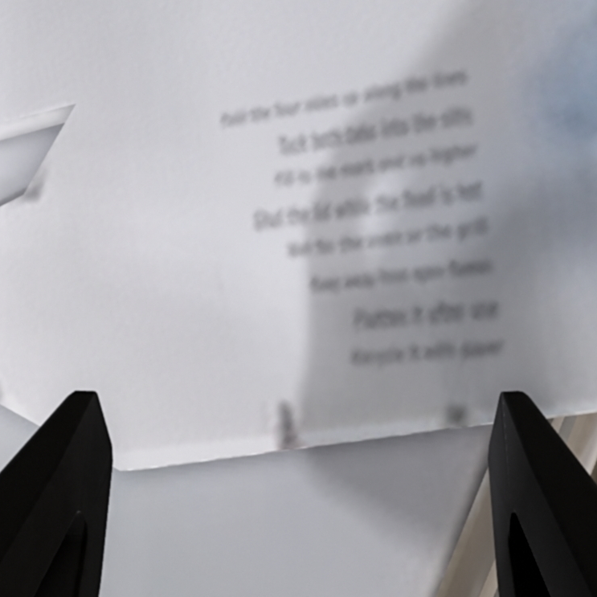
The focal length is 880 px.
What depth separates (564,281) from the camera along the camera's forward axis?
0.470ft

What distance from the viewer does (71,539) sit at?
0.355ft

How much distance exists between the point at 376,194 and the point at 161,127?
0.048 m

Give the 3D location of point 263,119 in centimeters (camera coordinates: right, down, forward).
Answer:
(-0.7, -3.4, 17.0)

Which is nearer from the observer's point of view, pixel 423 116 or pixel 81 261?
pixel 423 116

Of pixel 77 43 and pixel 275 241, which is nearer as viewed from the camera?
pixel 275 241

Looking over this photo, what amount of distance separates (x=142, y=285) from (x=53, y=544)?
82 mm

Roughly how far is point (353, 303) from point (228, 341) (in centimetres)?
2.5

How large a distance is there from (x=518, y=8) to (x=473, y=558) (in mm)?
99

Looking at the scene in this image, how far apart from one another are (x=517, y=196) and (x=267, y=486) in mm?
69

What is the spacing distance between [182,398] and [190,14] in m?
0.078

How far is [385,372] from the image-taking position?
0.152 metres

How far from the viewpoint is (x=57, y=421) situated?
10.5 cm

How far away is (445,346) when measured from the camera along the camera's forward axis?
0.149m

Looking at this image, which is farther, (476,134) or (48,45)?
(48,45)

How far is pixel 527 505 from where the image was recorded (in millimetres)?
97

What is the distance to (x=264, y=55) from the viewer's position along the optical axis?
0.172m

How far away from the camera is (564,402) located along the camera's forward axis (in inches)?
5.51

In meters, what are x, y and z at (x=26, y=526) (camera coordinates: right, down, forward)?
(-0.027, 0.023, 0.089)

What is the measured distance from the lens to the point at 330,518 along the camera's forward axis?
0.513 feet

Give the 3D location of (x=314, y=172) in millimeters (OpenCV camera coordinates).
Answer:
(3, -23, 164)
